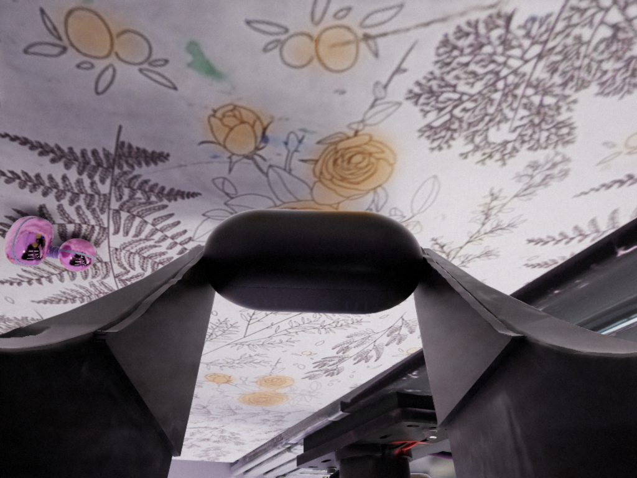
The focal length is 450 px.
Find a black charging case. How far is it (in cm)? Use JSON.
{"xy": [283, 260], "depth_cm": 12.4}
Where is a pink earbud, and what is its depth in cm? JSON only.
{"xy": [21, 243], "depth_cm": 15.3}
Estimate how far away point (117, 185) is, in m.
0.153
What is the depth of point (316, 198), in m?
0.161
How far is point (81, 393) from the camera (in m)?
0.074
